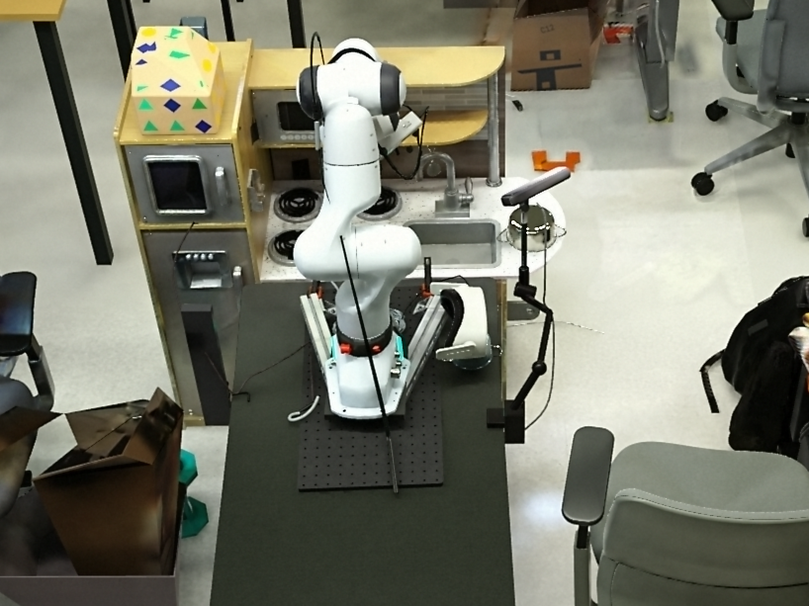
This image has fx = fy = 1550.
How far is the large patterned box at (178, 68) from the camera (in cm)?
349.8
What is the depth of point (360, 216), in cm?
403.4
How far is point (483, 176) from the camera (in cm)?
414.5
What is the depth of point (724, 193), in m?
4.977
